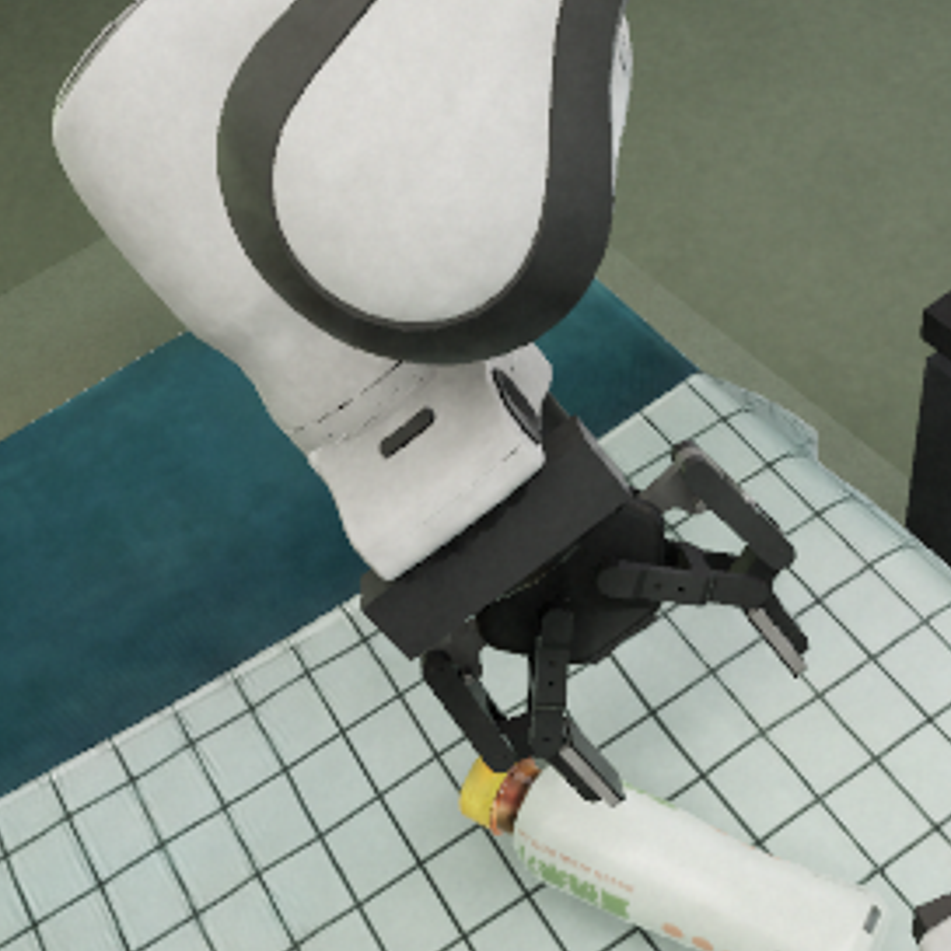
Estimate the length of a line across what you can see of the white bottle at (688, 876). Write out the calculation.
True size ≈ 5.4 cm
Endpoints: (660, 933), (713, 828)
Apparent size = sqrt((713 - 660)^2 + (933 - 828)^2) = 118 px
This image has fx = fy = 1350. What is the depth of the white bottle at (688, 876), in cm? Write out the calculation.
Depth = focal length * true size / apparent size = 1350 * 5.4 / 118 = 61.8 cm
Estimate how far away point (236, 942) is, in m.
0.68
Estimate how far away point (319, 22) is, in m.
0.31
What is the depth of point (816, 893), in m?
0.61
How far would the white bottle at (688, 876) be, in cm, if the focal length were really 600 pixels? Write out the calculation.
Depth = focal length * true size / apparent size = 600 * 5.4 / 118 = 27.5 cm
